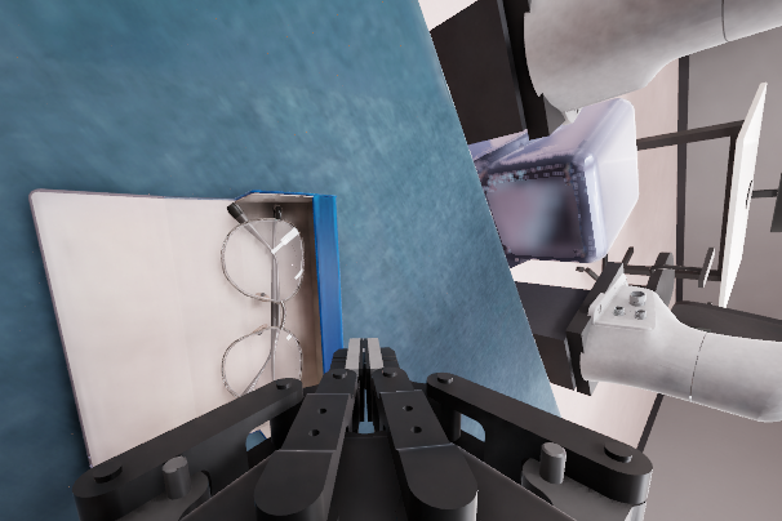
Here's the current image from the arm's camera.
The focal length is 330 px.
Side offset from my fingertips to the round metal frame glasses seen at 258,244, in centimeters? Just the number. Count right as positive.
-6.3
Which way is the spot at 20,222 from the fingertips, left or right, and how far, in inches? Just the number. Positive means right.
-6.1
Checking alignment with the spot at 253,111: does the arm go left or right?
left
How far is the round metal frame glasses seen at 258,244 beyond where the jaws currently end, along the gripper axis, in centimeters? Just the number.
5.9
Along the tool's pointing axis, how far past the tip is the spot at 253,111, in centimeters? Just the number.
7.9
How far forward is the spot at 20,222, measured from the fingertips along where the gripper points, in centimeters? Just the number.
1.2
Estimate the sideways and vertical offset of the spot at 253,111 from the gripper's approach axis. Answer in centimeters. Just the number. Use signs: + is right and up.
(-6.7, 13.1)
